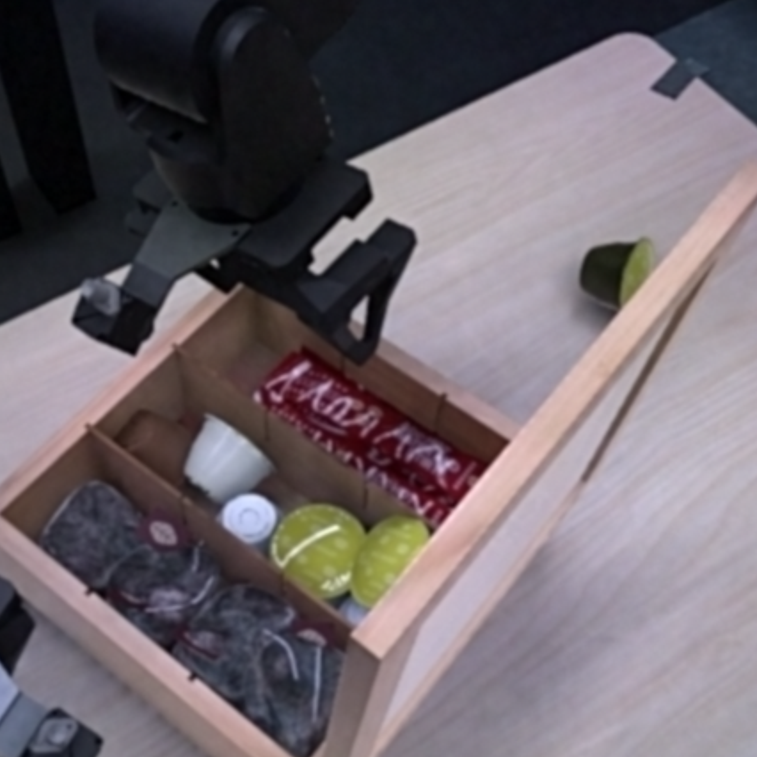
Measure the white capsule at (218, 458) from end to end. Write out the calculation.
Actual span ≈ 4.3 cm
Endpoints: (197, 437), (250, 490)
Apparent span = √((250 - 197)² + (490 - 437)²) = 75 px
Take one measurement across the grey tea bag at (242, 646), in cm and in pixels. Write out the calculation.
Actual span ≈ 5.7 cm
Endpoints: (204, 680), (291, 605)
Apparent span = √((291 - 204)² + (680 - 605)²) = 115 px
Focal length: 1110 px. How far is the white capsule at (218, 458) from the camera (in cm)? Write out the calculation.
Depth = focal length × actual span / apparent span = 1110 × 4.3 / 75 = 63.6 cm
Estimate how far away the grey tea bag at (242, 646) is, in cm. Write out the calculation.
Depth = focal length × actual span / apparent span = 1110 × 5.7 / 115 = 55.0 cm
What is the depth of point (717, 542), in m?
0.646
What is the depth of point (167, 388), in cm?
65.2
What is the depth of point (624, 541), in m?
0.647
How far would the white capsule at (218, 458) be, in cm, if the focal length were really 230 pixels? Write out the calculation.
Depth = focal length × actual span / apparent span = 230 × 4.3 / 75 = 13.2 cm
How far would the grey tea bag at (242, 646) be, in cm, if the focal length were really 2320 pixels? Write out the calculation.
Depth = focal length × actual span / apparent span = 2320 × 5.7 / 115 = 115.0 cm
